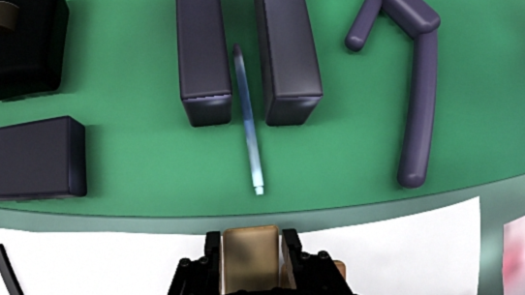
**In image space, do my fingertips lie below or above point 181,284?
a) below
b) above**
b)

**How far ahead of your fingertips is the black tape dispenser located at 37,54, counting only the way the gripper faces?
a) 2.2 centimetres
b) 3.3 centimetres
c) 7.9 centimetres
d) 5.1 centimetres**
c)

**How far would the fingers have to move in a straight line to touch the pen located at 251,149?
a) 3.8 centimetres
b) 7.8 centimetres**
b)

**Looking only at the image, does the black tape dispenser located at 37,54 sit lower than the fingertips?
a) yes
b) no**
b)

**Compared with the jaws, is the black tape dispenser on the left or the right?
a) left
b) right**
a)

